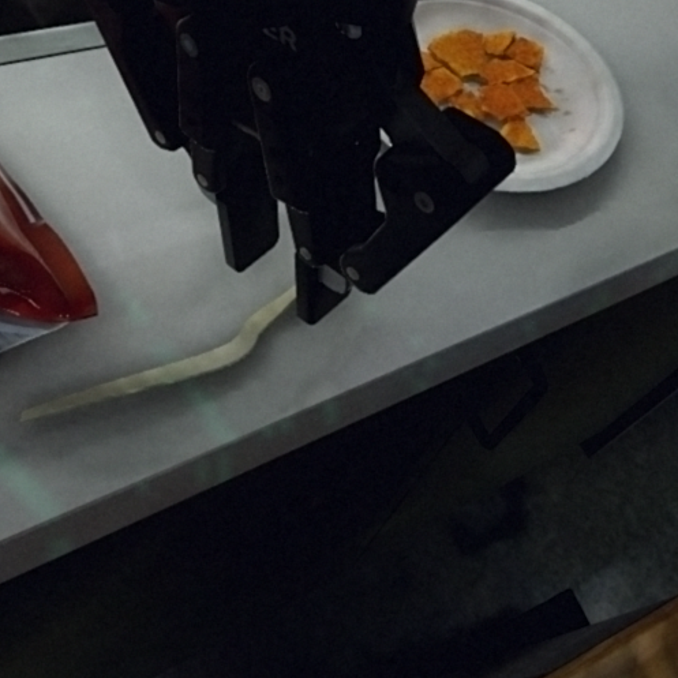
Could you tell me how far apart the point at (198, 22) and the plate at (561, 139) really are? I need it in meters. Answer in JSON.
Answer:
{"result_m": 0.23}
Looking at this photo, what's the depth of the plate at (561, 139)? I need it in meters. Answer in JSON.
Answer:
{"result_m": 0.35}
Guess how far the cream fork at (246, 337) is from the lens. I need it in meters. Answer in JSON.
Answer:
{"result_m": 0.28}
The point at (258, 366) or the point at (617, 30): which one is nearer the camera? Answer in JSON.
Answer:
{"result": "point at (258, 366)"}
Can you tell how far the point at (259, 11) is from the camera? I need it in meters. Answer in JSON.
Answer:
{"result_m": 0.13}
Estimate the camera's range to the point at (486, 158). I need it in meters. Answer in JSON.
Answer:
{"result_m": 0.16}
